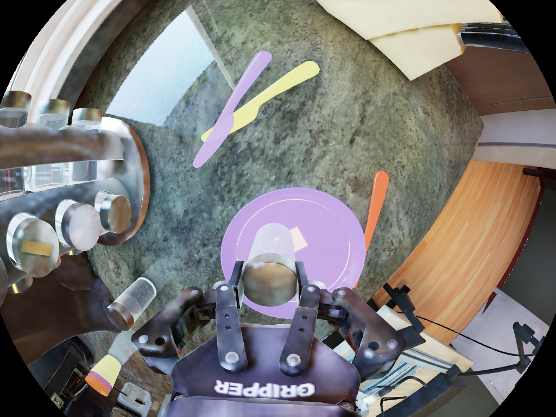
Input: Starting from the current fingertip position, how should the arm move in the gripper frame to reach the yellow plastic knife near x=243, y=118, in mm?
Output: Left 35 millimetres, up 140 millimetres, forward 97 millimetres
Input: how do i move the hand so it points straight at the purple plastic knife near x=225, y=127, left/right and up/down
Answer in mm.
Output: Left 57 millimetres, up 129 millimetres
Input: Tell me the along-axis distance from the gripper's tips to the purple plastic knife near x=225, y=127. Answer in mm.
Output: About 92 millimetres
